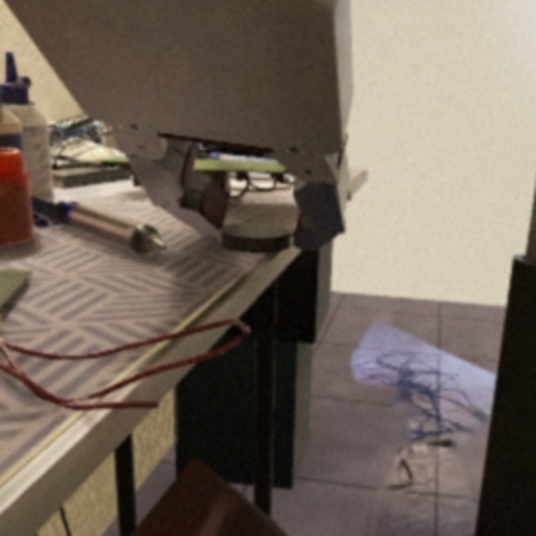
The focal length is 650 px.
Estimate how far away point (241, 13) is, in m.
0.277
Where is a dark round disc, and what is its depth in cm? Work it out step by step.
Pixel: (270, 241)
Opposite edges: (218, 237), (291, 237)
Span in pixels = 291 - 218 = 73 px
Actual span ≈ 5.6 cm
Depth = focal length × actual span / span in pixels = 650 × 5.6 / 73 = 49.9 cm
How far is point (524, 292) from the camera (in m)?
0.649
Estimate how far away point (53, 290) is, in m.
0.388
